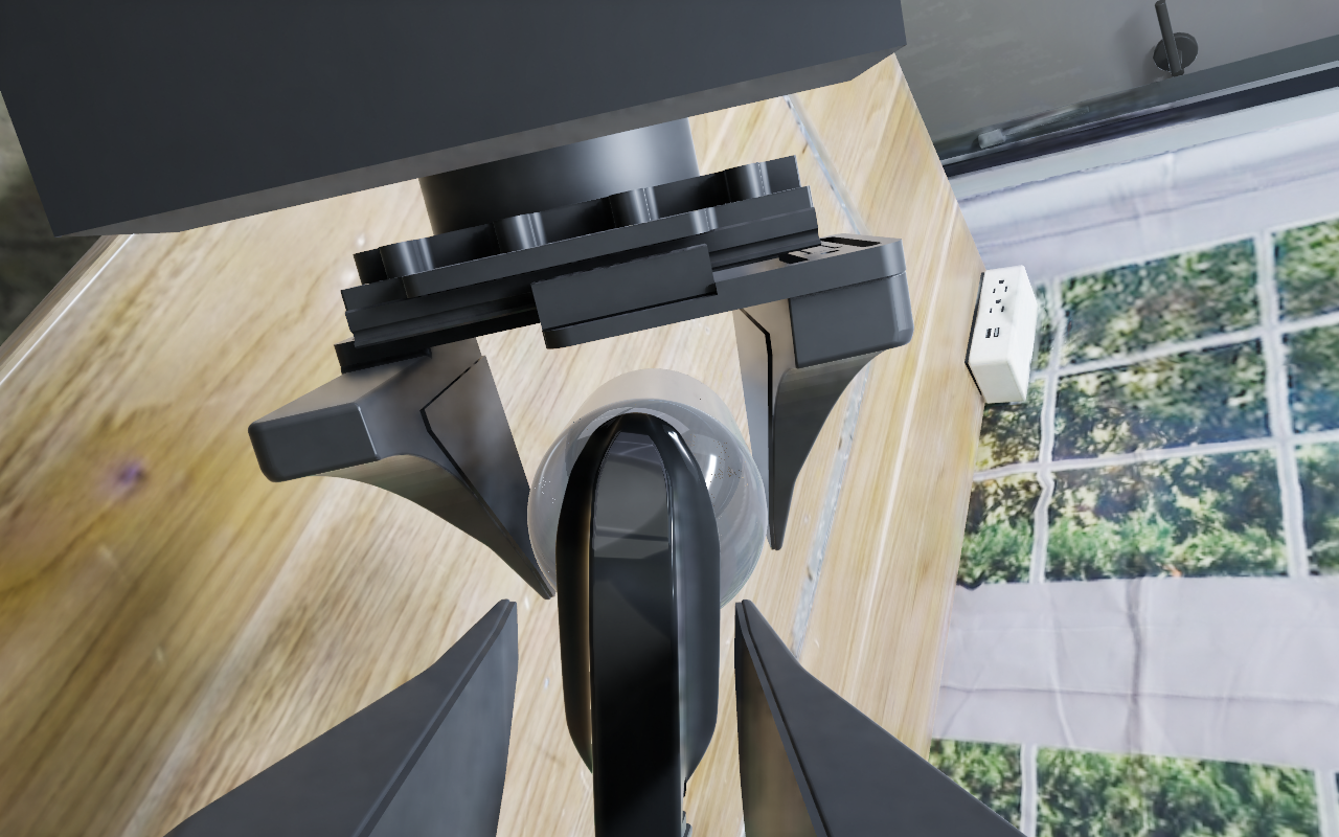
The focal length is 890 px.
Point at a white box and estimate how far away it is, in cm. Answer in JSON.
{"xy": [1011, 304], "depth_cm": 96.1}
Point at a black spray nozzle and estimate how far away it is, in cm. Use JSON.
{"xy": [625, 598], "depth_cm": 14.8}
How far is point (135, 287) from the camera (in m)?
0.290
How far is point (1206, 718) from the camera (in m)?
0.690
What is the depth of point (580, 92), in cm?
9.0
